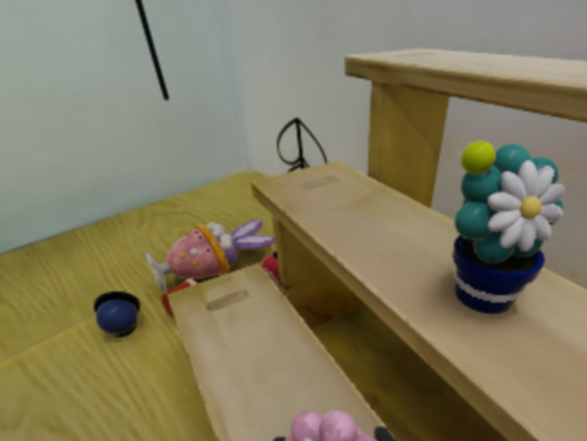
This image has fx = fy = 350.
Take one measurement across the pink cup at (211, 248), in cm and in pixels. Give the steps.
Actual size ~ 10.6 cm
Edges: (154, 277), (262, 224)
Apparent size = sqrt((262 - 154)**2 + (277 - 224)**2) = 120 px
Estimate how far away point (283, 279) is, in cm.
21.7
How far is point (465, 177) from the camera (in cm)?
9.1
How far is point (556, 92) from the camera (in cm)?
11.1
